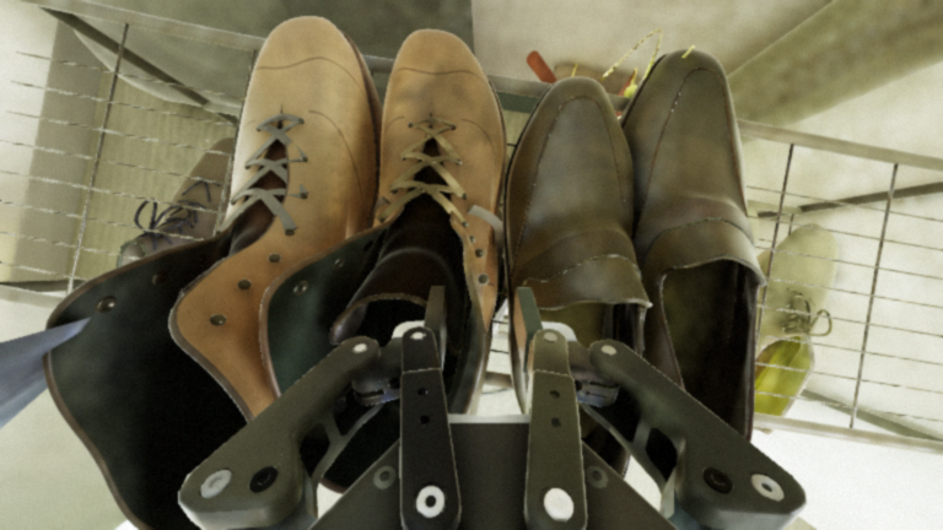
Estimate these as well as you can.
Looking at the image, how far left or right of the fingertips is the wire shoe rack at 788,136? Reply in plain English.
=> 297 millimeters to the right, roughly.
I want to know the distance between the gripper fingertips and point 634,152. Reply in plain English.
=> 195 millimeters away.
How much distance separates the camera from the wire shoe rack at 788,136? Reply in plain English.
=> Roughly 303 millimeters from the viewpoint.
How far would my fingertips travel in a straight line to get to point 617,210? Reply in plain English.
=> 147 millimeters, roughly.
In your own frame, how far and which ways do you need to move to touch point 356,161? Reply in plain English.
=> I'd say 88 millimeters to the left, 54 millimeters up and 103 millimeters forward.
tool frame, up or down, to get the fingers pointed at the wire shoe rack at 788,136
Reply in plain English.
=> For pointing at the wire shoe rack at 788,136, the required vertical shift in gripper coordinates is up.
